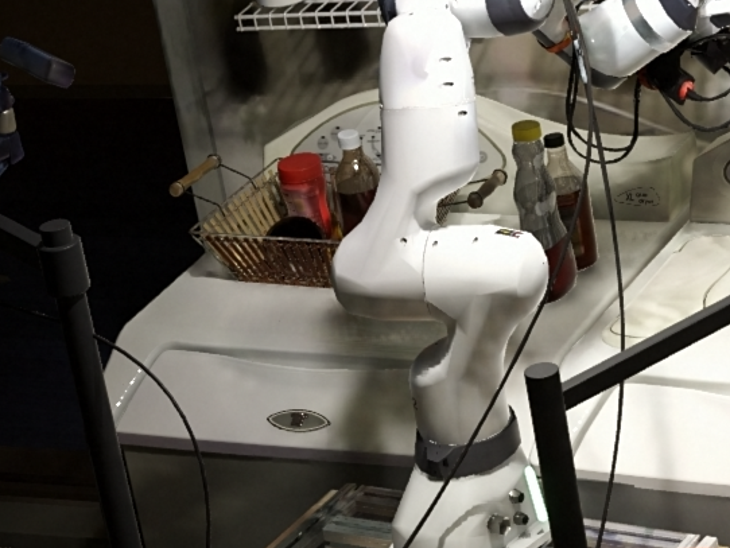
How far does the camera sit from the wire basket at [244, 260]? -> Its depth is about 4.14 m.
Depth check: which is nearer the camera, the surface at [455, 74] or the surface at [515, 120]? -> The surface at [455, 74] sits closer.
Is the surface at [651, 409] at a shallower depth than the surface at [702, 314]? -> No
